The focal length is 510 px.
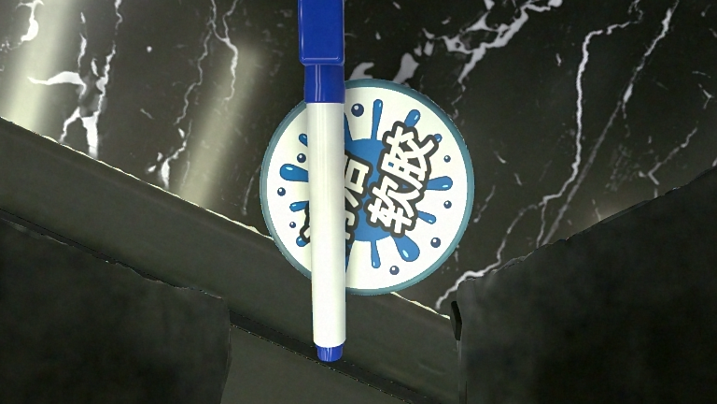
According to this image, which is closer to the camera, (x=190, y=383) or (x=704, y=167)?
(x=190, y=383)

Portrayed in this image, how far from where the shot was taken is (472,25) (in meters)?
0.21

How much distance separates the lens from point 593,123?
0.21 metres

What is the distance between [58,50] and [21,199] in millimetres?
71

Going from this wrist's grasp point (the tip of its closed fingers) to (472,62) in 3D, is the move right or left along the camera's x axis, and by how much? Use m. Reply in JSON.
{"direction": "right", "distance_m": 0.050}

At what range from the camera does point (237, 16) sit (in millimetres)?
208

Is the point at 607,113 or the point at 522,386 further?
the point at 607,113

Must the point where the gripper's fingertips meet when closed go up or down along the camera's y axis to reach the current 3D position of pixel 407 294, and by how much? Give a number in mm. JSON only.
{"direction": "down", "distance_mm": 28}

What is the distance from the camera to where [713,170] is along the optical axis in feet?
0.08

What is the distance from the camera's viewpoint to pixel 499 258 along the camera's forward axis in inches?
8.69

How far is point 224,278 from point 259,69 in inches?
3.77

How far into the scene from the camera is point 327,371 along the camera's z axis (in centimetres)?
22.6

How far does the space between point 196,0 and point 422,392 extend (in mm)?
201

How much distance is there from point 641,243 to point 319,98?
107 millimetres

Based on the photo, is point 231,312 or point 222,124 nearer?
point 222,124

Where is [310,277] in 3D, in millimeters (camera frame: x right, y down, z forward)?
(-14, 22, 149)

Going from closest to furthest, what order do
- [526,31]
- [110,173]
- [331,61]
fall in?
[331,61]
[526,31]
[110,173]

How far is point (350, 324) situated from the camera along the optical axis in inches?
9.31

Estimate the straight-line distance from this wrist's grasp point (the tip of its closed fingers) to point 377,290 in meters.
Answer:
0.07

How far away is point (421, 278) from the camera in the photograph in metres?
0.15

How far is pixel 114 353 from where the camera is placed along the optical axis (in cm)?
4.9

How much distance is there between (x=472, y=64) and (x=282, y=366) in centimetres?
15.4

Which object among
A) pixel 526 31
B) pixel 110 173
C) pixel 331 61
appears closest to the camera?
pixel 331 61

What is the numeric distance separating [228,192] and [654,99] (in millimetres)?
183

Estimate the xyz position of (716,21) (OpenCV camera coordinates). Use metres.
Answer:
(0.145, -0.073, 0.204)

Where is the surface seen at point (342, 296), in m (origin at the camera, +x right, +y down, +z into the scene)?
(-0.005, 0.026, 0.141)

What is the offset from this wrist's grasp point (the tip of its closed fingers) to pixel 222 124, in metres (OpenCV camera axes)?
(-0.055, -0.045, 0.133)
